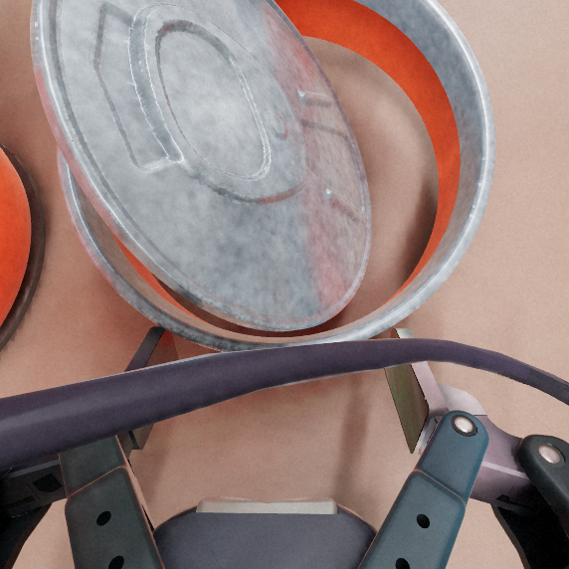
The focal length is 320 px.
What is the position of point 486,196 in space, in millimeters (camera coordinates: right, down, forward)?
(75, -33, 116)

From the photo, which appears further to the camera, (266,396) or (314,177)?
(266,396)

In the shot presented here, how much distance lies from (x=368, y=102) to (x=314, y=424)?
0.18 meters

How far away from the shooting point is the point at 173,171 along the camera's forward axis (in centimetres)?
8.7

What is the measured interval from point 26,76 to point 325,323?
0.806ft

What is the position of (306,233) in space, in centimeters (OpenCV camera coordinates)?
(0.9, -1.9, 12.1)

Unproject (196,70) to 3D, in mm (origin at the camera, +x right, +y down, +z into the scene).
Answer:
(-26, -63, 97)

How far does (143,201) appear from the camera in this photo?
81 mm

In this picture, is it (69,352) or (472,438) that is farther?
(69,352)

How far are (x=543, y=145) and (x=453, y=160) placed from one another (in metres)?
0.07

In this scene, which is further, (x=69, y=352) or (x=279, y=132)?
(x=69, y=352)

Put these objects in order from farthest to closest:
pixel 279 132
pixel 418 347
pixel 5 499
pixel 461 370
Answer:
pixel 461 370
pixel 279 132
pixel 5 499
pixel 418 347

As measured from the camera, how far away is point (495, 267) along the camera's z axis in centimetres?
16.4

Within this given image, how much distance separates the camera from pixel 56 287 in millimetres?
181

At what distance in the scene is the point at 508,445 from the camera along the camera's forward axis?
0.269ft

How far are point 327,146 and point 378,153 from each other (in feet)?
0.17

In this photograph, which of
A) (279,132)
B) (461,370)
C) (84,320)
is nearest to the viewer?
(279,132)

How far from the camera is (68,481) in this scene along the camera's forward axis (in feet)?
0.24

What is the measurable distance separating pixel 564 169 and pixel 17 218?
29.1 cm

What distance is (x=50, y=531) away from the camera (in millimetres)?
155

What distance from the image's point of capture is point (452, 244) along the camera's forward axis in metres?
0.12

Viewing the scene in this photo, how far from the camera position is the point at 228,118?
0.332ft

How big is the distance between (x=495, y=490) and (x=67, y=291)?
20.4 centimetres
